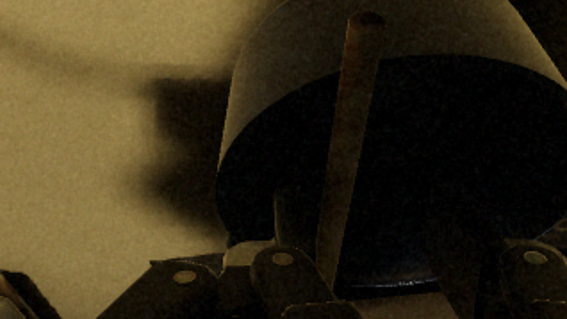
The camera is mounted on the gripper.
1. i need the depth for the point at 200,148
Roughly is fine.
approximately 25 cm
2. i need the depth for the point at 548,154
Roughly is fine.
approximately 21 cm
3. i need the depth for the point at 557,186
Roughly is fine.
approximately 20 cm
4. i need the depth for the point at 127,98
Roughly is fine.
approximately 23 cm
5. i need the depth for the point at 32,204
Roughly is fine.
approximately 27 cm
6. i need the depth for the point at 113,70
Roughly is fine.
approximately 22 cm
